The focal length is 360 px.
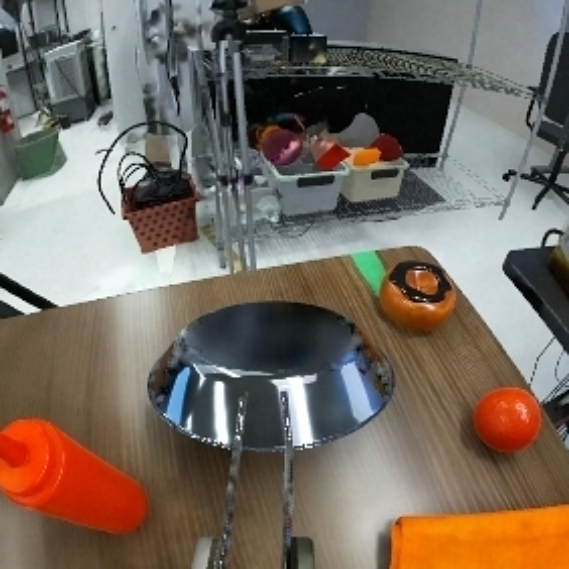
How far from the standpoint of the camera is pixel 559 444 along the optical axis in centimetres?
18.2

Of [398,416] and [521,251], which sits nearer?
[398,416]

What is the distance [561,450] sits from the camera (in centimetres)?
17.8

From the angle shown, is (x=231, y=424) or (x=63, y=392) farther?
(x=63, y=392)

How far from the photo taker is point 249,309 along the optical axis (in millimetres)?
217

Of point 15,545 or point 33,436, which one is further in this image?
point 15,545

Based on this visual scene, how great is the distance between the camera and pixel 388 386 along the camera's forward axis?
0.564 feet

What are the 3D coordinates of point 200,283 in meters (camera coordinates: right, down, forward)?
(-0.068, -0.001, 0.290)

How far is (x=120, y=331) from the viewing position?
0.251 meters

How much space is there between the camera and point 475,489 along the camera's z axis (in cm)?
16.8

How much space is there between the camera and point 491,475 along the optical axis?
0.173 m

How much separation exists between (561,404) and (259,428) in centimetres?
27.4

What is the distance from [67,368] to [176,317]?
0.091 metres

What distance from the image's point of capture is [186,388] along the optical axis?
0.500ft

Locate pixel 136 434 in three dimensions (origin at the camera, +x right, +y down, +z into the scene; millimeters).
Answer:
(-90, 90, 193)

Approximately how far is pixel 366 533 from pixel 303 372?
0.099m

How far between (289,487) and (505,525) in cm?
13.1
